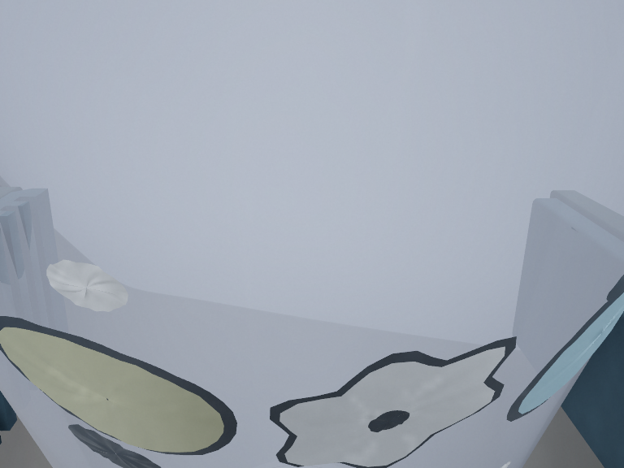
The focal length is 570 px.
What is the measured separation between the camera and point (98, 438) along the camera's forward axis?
0.038m

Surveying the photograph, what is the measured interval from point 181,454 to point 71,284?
0.61 inches

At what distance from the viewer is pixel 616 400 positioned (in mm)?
60

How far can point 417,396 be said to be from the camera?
0.108 feet

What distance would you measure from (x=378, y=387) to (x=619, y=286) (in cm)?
1.7

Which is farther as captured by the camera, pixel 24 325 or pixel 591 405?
pixel 591 405

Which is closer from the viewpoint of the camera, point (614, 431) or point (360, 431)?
point (360, 431)

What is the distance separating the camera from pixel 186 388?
32 millimetres

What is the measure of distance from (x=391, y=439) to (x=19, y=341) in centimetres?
2.3

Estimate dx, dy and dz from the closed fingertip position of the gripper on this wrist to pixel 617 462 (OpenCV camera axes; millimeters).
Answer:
(35, 19, -23)

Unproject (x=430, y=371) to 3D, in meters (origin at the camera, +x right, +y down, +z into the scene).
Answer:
(0.007, 0.008, 0.032)

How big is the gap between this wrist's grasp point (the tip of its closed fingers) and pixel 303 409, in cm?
5.2

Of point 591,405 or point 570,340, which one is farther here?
point 591,405

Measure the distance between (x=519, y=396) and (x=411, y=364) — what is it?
1.2 cm

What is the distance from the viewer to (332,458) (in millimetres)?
36

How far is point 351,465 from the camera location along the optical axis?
37mm

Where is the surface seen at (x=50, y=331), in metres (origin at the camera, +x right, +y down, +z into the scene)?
(-0.014, 0.005, 0.031)

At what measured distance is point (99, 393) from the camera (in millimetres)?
34

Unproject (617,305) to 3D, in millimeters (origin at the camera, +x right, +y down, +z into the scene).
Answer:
(20, 5, 38)

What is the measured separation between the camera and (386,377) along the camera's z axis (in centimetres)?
3.1

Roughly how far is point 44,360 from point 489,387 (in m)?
0.027

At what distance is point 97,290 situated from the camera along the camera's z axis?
0.027 m
